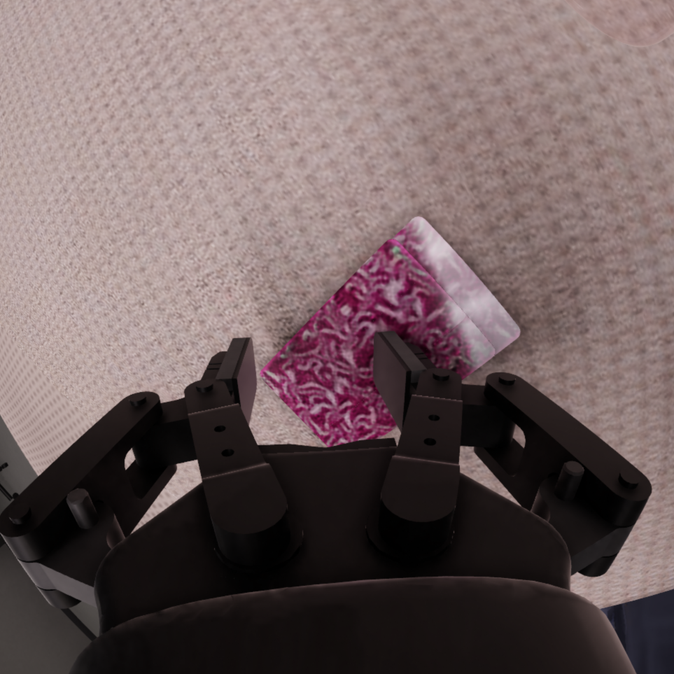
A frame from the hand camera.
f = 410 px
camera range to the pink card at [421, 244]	14.3 cm
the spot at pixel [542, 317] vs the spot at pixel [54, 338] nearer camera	the spot at pixel [542, 317]
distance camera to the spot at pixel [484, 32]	11.1 cm
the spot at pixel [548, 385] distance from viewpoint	14.7 cm
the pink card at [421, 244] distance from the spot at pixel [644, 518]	16.5 cm
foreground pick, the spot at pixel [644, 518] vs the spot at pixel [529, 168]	the spot at pixel [529, 168]
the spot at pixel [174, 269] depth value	18.7 cm
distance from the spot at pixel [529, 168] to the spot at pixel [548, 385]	8.1 cm
